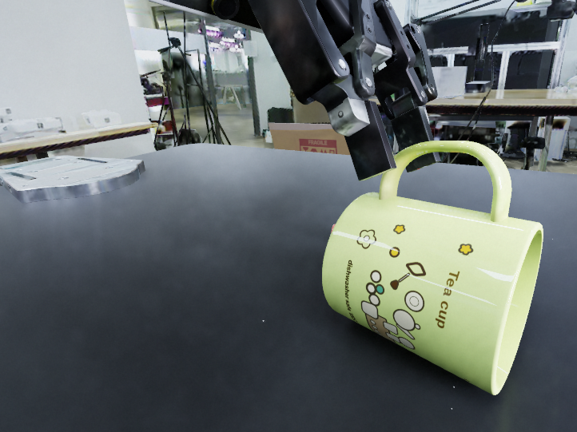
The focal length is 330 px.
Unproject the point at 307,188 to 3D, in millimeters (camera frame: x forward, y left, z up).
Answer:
(484, -31, 41)

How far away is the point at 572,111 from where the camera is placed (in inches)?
41.91

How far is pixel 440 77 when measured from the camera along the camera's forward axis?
1260 millimetres

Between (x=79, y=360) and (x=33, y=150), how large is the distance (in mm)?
1530

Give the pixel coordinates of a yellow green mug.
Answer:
[439,269]

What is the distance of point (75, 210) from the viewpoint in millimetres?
464

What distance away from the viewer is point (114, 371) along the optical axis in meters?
0.203

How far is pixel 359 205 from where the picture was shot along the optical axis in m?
0.192

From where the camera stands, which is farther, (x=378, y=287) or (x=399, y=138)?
(x=399, y=138)

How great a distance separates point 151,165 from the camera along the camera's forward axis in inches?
26.82

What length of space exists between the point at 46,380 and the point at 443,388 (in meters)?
0.216

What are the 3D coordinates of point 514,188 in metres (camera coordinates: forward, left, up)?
(0.425, -0.315, 0.038)

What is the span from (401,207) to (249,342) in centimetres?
12.5

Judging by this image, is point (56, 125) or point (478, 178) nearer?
point (478, 178)

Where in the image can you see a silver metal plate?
(81, 171)

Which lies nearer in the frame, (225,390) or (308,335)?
(225,390)

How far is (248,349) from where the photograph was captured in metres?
0.207

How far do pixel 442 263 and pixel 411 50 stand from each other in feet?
0.434

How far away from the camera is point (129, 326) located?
0.780 ft
